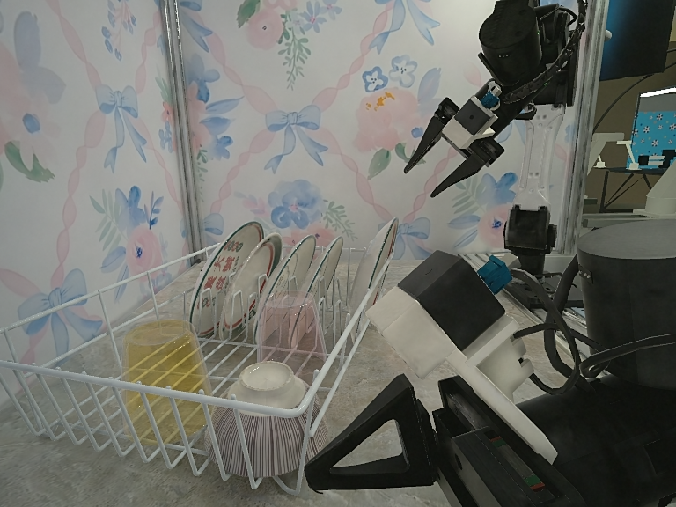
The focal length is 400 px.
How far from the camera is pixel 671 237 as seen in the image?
0.171 m

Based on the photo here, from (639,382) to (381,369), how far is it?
374mm

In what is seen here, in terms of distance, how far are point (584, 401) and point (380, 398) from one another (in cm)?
10.5

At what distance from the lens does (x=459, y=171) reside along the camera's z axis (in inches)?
20.32

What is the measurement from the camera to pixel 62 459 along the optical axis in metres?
0.378

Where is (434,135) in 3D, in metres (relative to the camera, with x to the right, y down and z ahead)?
(0.125, -0.154, 0.516)

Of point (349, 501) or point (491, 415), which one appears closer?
point (491, 415)

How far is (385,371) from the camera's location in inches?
20.48

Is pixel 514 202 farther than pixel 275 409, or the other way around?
pixel 514 202

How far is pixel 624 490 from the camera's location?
16.6cm

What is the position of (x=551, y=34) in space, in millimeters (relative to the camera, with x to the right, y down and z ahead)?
(266, -272, 495)

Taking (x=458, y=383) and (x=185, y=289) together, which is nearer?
(x=458, y=383)

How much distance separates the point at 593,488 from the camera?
6.48 inches

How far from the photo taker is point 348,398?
18.34 inches

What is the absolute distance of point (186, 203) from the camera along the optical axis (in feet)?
3.463

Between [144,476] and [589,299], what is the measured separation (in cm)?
38.2

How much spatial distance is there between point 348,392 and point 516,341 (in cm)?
33.3
